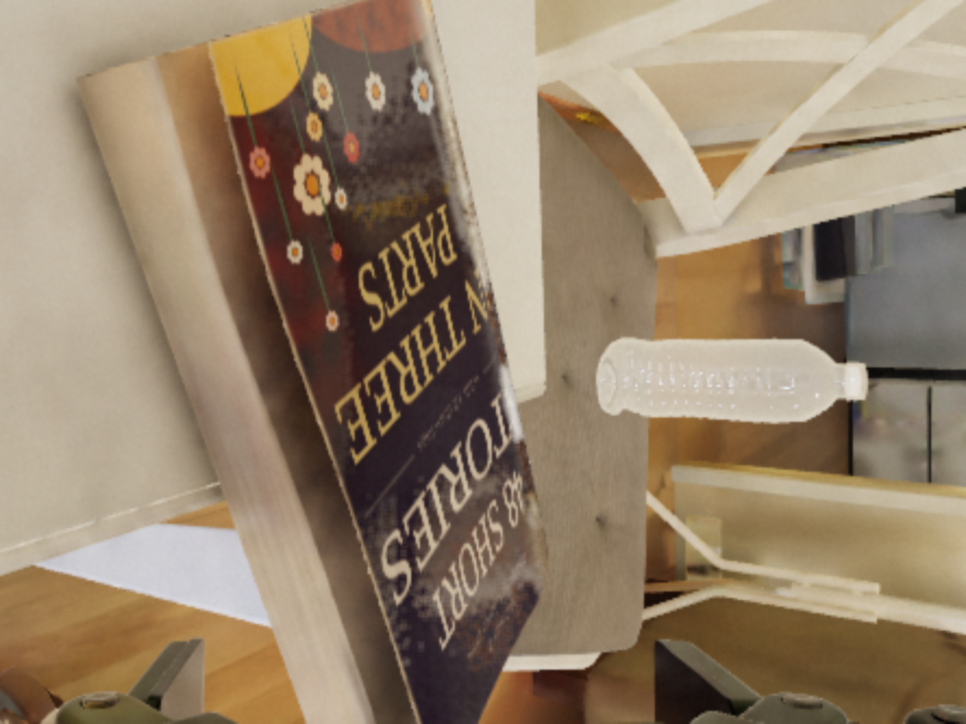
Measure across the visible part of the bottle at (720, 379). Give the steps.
Physical size ~ 6.2 cm
Opposite edges: (720, 419), (721, 339)
Size in the image = sqrt((721 - 720)**2 + (419 - 339)**2) = 80 px
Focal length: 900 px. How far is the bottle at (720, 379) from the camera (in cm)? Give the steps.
Distance from the camera = focal length * physical size / size in the image = 900 * 6.2 / 80 = 69.8 cm
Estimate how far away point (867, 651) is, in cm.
167.6
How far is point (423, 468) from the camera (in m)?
0.23
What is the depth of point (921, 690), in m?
1.50
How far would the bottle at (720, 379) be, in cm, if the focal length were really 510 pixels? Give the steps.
Distance from the camera = focal length * physical size / size in the image = 510 * 6.2 / 80 = 39.5 cm
